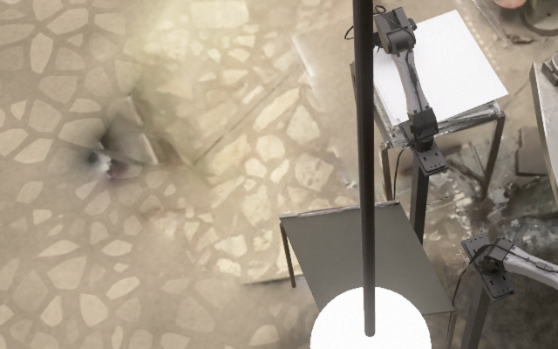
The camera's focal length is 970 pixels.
> I need the actual distance from the metal stand @ <491, 153> to the white sheet @ <455, 18>, not the on-screen one. Use meters.
0.55 meters
> Find the depth of the white sheet @ <455, 18>. Use meters.
3.40 meters
> What's the camera depth reading for the metal stand @ <491, 153>, in meters?
3.62 meters
> how far point <324, 249> from point <384, 45>
Use meters.
0.74 meters
